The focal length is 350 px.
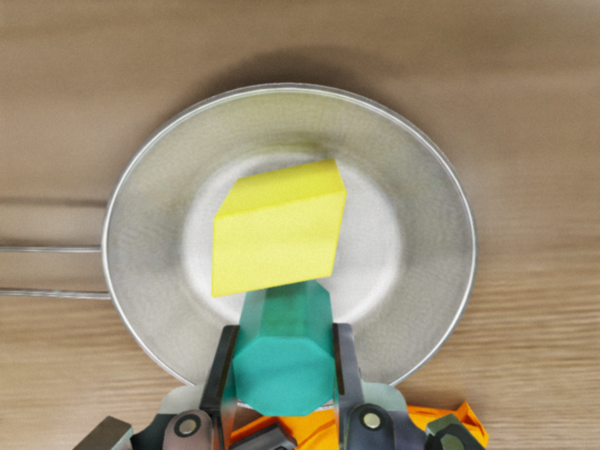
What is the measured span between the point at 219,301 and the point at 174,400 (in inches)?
2.33

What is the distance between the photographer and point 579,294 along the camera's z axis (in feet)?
0.529

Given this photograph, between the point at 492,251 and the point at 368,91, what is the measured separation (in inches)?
3.43

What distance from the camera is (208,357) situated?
0.157 meters

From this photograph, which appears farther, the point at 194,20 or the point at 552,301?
the point at 552,301

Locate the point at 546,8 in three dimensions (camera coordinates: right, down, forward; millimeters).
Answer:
(81, -71, 117)

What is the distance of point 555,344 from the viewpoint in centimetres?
17.3

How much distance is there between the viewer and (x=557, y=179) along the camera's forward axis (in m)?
0.140

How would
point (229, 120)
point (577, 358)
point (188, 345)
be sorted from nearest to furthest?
point (229, 120) < point (188, 345) < point (577, 358)

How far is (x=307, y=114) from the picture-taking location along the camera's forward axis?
0.378ft

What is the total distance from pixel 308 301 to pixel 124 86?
0.103 meters

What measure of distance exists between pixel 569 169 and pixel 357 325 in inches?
4.22

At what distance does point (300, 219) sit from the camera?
0.101 meters

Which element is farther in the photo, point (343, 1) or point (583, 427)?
point (583, 427)

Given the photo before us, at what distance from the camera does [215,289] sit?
111 mm

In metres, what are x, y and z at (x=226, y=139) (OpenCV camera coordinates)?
(-0.026, -0.030, 0.124)

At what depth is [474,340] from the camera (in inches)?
6.77
